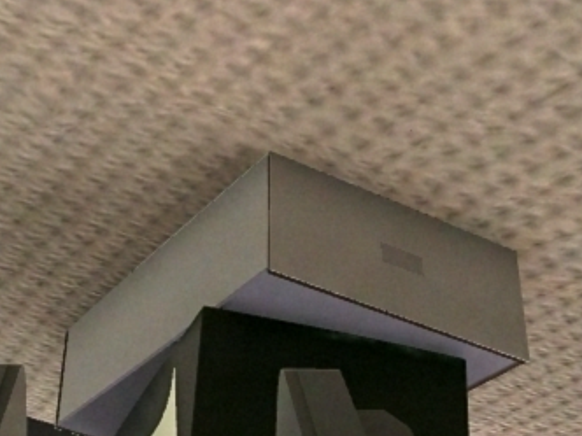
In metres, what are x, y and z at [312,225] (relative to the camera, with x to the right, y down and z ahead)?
(0.006, 0.002, 0.375)

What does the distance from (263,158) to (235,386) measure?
67mm

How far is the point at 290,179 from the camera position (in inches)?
14.88

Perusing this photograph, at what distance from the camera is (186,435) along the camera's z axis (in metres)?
0.35

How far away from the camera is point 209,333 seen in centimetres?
36.7

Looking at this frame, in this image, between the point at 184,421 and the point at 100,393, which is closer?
the point at 184,421

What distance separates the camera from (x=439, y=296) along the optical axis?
391 mm

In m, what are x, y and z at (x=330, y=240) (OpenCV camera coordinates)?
(0.011, 0.007, 0.376)

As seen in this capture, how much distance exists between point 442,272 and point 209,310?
0.07 metres

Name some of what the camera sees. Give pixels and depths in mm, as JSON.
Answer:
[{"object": "shallow rectangular box", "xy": [426, 293], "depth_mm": 389}]

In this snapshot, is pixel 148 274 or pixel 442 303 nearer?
pixel 442 303

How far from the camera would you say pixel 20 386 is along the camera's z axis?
15.0cm

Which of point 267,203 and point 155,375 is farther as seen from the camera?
point 155,375

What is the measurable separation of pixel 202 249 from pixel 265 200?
34mm

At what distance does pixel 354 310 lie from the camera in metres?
0.38

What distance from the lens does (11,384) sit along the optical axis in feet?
0.48

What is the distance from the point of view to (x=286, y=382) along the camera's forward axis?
150 mm
